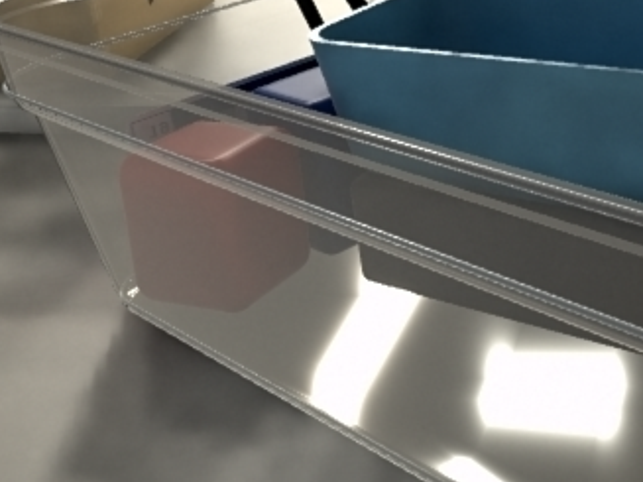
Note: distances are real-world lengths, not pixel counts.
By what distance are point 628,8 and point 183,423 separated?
0.598ft

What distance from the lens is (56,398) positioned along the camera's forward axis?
359 millimetres

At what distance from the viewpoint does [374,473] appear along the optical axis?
304 millimetres

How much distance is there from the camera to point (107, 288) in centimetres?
42.1

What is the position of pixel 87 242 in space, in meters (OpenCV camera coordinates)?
(-0.086, 0.000, 0.459)

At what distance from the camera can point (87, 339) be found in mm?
389

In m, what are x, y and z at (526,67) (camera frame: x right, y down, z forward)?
(0.053, -0.045, 0.315)

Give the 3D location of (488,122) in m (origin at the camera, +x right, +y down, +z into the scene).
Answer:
(0.046, -0.032, 0.333)

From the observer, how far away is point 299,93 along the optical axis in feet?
1.315

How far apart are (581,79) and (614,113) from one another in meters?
0.012

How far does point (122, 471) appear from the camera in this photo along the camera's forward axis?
321 mm

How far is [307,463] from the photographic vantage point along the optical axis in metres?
0.312

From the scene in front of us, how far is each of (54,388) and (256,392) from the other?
0.204 feet

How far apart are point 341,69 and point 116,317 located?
0.365ft

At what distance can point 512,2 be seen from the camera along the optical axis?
1.305 ft

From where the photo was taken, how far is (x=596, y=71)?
0.301 meters
